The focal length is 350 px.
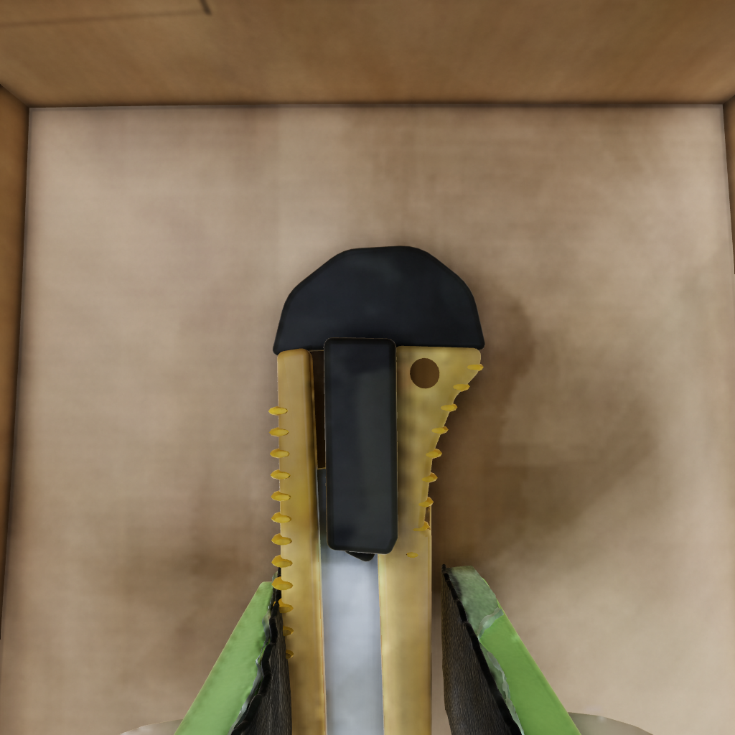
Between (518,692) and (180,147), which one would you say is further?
(180,147)

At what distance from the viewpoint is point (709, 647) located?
84mm

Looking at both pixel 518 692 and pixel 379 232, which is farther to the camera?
pixel 379 232

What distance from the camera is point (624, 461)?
0.086m

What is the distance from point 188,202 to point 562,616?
13.9 cm

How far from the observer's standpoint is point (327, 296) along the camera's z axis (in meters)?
0.060

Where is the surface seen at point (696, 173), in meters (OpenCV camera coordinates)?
(0.084, -0.049, 0.089)

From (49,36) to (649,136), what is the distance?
0.140 m

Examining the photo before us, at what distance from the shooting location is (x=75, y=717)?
85 millimetres

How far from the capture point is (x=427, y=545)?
57mm

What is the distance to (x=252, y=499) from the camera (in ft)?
0.286

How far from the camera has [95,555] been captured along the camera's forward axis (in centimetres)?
8.7

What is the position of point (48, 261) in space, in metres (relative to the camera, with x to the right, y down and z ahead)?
(-0.082, -0.027, 0.090)

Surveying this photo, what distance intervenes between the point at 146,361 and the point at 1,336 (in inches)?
1.32

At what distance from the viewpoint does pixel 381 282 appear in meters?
0.060

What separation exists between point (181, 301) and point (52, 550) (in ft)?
0.229
